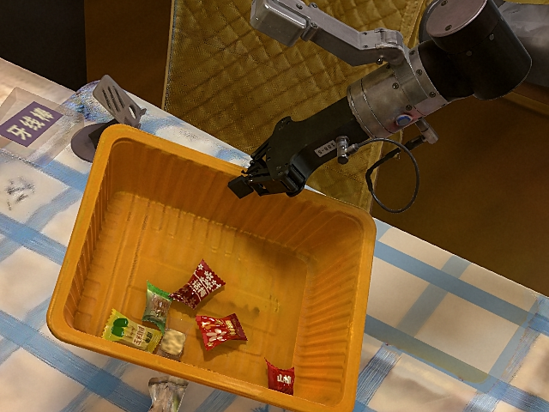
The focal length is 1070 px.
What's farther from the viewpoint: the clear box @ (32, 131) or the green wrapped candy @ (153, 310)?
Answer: The clear box.
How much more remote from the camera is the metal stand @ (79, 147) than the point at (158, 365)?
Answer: About 51.1 cm.
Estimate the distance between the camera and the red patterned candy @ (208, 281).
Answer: About 99.3 cm.
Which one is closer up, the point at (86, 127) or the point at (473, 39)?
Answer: The point at (473, 39).
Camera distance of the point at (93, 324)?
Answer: About 94.8 cm.
